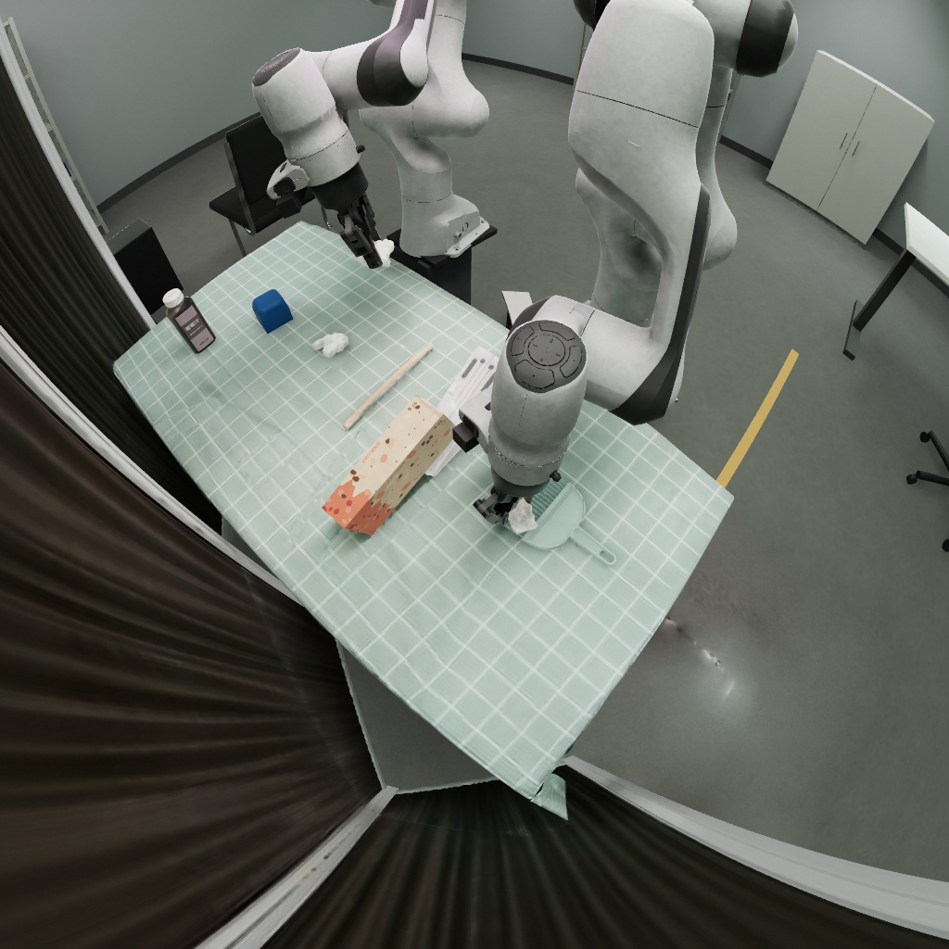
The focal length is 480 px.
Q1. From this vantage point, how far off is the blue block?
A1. Approximately 864mm

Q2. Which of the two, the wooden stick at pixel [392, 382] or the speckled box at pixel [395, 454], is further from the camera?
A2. The wooden stick

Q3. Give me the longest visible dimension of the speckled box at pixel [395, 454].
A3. Approximately 205mm

